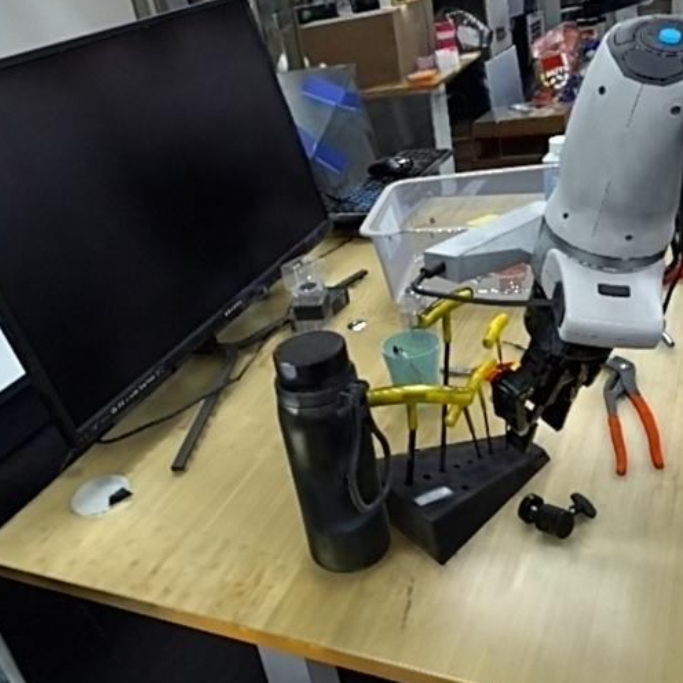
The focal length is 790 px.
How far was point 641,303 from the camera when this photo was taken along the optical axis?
20.79 inches

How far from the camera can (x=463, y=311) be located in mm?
1234

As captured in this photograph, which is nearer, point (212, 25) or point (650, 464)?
point (650, 464)

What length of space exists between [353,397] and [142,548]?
33.8 centimetres

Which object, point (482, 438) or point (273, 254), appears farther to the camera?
point (273, 254)

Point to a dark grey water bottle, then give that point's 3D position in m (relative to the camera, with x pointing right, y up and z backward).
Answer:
(329, 428), at (-0.011, -0.076, -0.688)

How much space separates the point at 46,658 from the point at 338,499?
1.401 meters

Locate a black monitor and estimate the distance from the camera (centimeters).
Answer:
[105, 236], 99.3 centimeters

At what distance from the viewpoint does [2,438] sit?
4.329ft

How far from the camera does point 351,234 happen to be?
63.48 inches

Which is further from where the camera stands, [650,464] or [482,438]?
[482,438]

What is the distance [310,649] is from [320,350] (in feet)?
0.879

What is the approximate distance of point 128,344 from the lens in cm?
100.2

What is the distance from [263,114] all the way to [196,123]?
18.2 centimetres

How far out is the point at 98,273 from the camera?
975 mm

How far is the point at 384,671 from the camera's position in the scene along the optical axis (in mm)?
668

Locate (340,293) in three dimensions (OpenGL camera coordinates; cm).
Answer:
(-0.3, 7.8, -130.3)

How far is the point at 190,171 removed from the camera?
114.9 centimetres

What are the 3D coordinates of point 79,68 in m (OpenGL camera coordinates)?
(-0.333, 0.345, -0.993)
